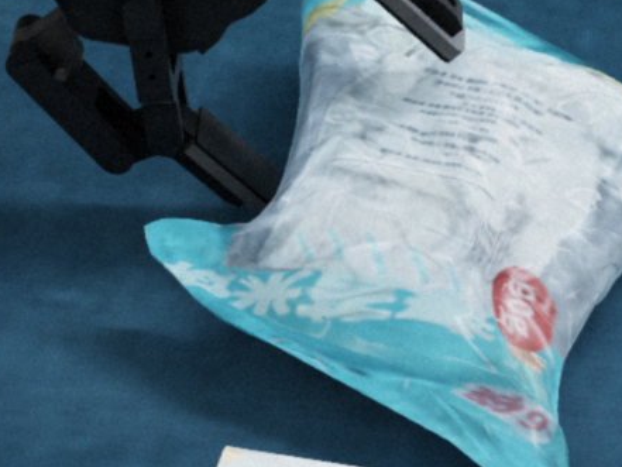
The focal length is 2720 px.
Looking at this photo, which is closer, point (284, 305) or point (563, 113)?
point (284, 305)

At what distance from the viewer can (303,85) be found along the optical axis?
93.4 cm

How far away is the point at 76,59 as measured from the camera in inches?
36.21

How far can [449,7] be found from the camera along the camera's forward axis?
89.8 cm

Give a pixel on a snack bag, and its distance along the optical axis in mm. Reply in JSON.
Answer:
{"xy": [459, 239], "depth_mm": 872}

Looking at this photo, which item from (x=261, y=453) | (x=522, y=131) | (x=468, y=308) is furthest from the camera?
(x=522, y=131)

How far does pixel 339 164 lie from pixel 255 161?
62 mm

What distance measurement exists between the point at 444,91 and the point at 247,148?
0.076 metres

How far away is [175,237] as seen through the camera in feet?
2.920

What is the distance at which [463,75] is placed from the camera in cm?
93.1

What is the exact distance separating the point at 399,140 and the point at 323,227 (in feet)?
0.155

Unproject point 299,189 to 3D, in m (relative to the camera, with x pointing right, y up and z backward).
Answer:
(-0.004, 0.014, -0.887)

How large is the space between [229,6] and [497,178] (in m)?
0.105

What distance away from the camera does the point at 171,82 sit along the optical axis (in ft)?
2.983

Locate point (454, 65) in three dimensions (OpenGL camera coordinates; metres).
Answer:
(0.049, 0.058, -0.934)

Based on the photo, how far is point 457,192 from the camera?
34.61 inches

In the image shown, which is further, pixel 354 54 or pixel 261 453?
pixel 354 54

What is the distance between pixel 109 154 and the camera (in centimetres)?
93.3
